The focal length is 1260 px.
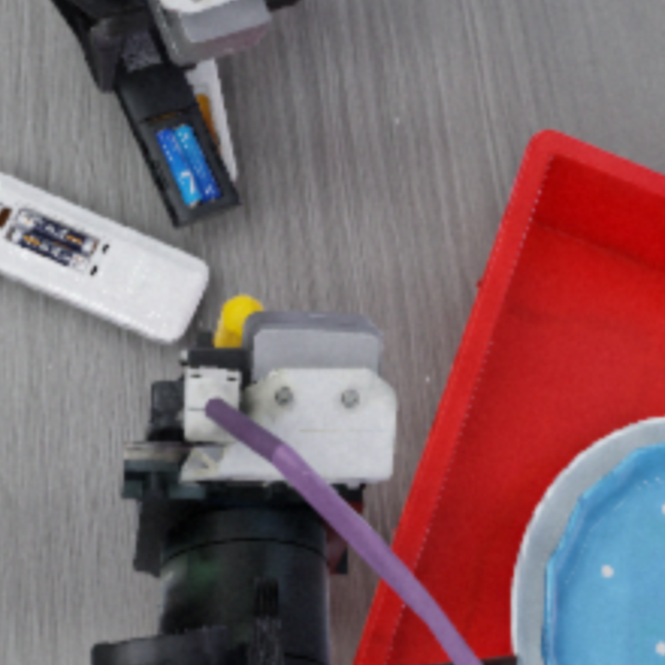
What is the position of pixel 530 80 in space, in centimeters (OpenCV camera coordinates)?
(12.2, -15.5, 75.9)

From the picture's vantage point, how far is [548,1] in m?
0.78

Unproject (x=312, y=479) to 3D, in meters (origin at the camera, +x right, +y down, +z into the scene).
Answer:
(-0.005, 0.035, 0.312)

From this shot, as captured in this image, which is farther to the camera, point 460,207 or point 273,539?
point 460,207

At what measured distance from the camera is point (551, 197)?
2.308ft

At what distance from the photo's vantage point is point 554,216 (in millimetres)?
721

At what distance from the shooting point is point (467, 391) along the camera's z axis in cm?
62.0

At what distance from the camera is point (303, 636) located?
1.359ft

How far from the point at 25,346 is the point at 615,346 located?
32.6 cm

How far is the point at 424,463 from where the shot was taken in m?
0.61

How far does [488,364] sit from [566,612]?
14.2cm

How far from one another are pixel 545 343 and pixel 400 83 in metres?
0.18

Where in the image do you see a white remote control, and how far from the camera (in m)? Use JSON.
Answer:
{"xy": [149, 279], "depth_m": 0.669}

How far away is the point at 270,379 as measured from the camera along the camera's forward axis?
0.37m

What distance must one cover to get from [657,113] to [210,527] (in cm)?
46.4

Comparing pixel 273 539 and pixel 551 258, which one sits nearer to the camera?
pixel 273 539

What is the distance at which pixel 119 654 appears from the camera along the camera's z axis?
0.34 m
